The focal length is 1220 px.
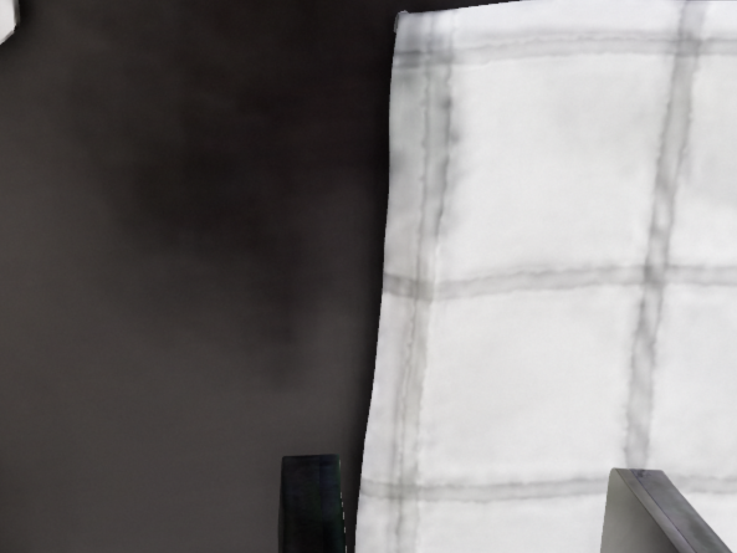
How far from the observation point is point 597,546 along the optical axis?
0.207 m

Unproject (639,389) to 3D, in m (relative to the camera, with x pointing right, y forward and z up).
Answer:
(0.043, 0.200, -0.018)

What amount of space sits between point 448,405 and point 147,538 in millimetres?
57

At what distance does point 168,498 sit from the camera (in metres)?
0.204

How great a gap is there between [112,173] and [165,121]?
1.2 centimetres

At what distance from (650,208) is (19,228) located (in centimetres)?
9.7

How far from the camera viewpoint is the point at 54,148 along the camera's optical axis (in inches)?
7.22

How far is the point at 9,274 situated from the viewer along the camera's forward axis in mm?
189

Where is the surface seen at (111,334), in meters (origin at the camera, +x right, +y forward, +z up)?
(-0.041, 0.194, -0.009)

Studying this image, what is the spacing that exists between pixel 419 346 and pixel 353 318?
0.039 ft

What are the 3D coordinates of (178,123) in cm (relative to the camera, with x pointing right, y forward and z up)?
(-2.9, 18.4, 2.3)

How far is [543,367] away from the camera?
197 mm

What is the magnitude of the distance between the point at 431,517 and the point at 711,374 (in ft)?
0.165

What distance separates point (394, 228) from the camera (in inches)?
7.37

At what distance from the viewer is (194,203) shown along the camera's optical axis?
0.188 meters

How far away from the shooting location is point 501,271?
0.191 metres

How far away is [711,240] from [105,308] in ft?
0.313

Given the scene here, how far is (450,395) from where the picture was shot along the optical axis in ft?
0.644
